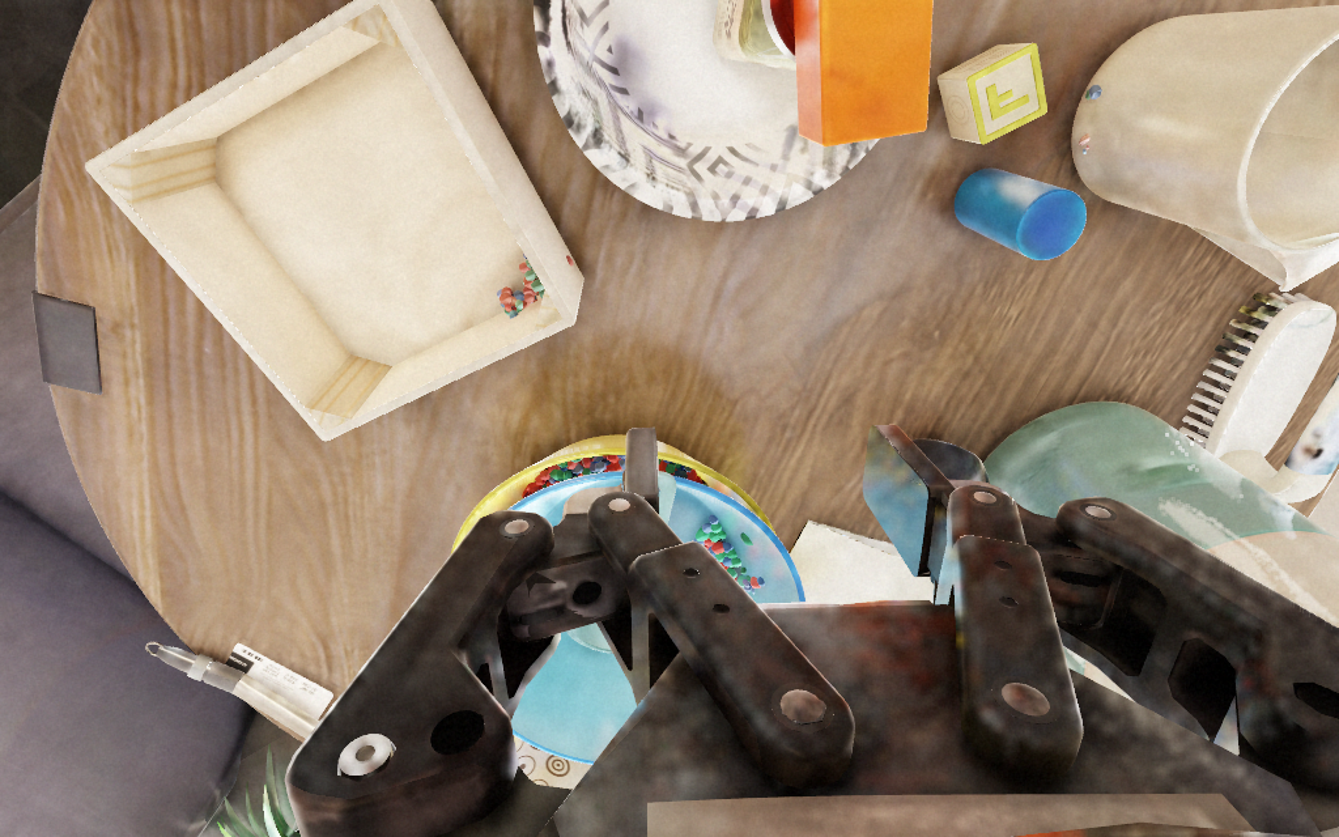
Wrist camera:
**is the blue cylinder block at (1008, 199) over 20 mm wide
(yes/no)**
Yes.

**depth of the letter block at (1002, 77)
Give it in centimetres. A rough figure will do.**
27

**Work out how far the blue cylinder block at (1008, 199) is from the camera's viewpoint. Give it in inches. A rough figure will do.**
11

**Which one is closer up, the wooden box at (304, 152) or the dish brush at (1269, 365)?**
wooden box

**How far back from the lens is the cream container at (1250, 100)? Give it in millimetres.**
218

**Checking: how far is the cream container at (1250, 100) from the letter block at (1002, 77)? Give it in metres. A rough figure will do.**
0.08

